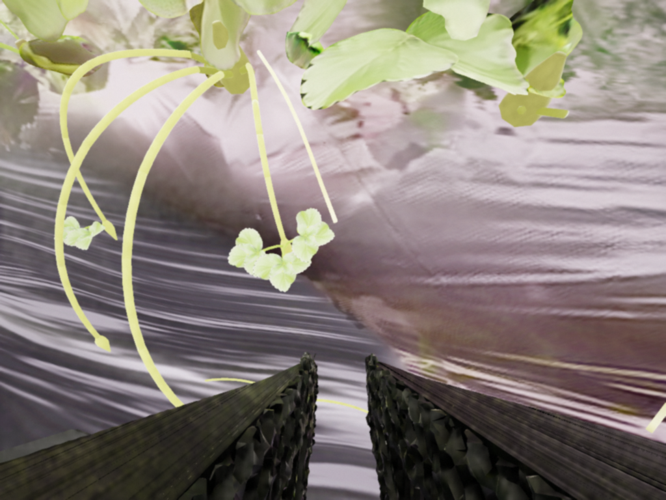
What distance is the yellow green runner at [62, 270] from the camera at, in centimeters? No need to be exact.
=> about 16 centimeters
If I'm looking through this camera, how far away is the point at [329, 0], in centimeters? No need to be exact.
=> about 14 centimeters
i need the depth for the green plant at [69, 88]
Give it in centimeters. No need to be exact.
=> about 16 centimeters
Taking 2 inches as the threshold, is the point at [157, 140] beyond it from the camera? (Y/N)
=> Y
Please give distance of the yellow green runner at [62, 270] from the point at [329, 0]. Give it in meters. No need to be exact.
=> about 0.23 meters
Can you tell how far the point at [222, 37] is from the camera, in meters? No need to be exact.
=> about 0.16 meters
